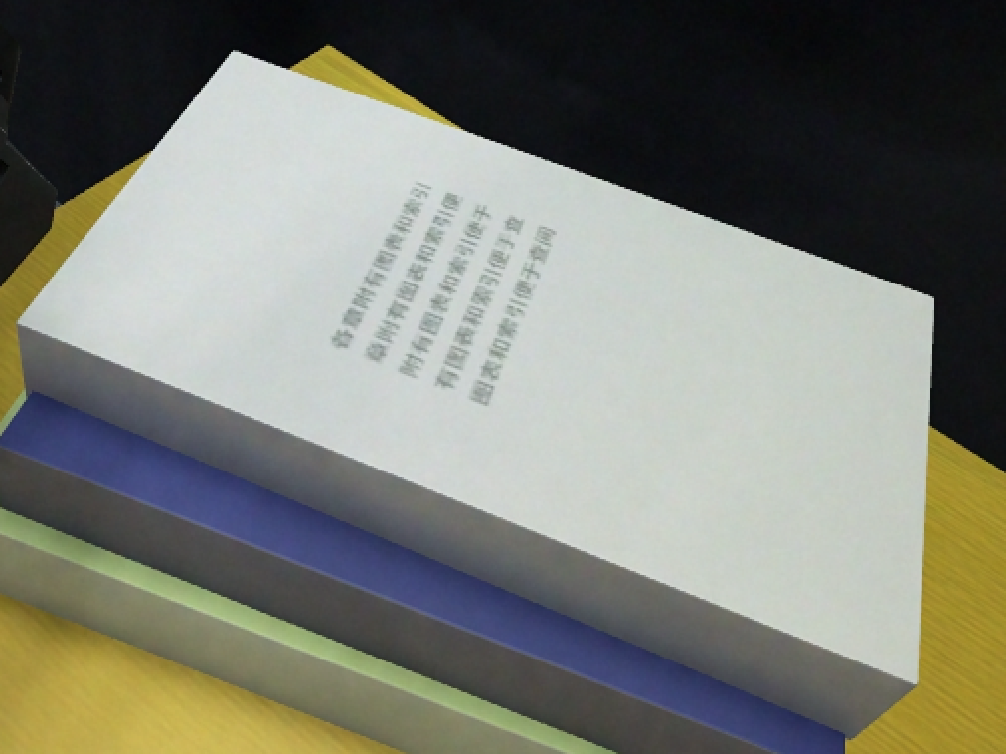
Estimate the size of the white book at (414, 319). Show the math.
True size ≈ 25.8 cm
Endpoints: (117, 196), (924, 532)
Apparent size = √((924 − 117)² + (532 − 196)²) = 874 px
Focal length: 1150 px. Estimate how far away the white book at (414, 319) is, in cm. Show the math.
Depth = focal length × true size / apparent size = 1150 × 25.8 / 874 = 33.9 cm
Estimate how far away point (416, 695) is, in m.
0.338
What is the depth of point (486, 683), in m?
0.333
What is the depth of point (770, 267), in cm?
38.4
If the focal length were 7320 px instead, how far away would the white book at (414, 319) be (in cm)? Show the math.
Depth = focal length × true size / apparent size = 7320 × 25.8 / 874 = 216.1 cm
